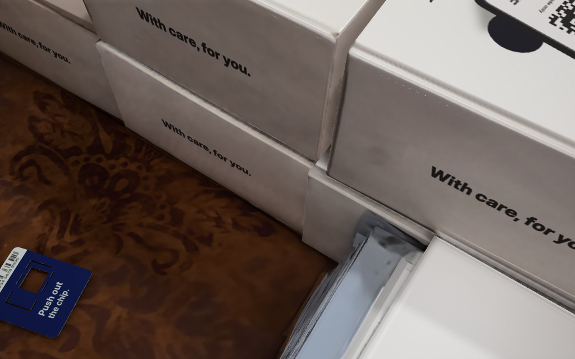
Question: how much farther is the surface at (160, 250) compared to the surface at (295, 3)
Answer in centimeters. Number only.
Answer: 13.0

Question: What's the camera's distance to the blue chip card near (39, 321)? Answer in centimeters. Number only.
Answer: 30.4

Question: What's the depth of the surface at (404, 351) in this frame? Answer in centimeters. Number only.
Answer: 22.0

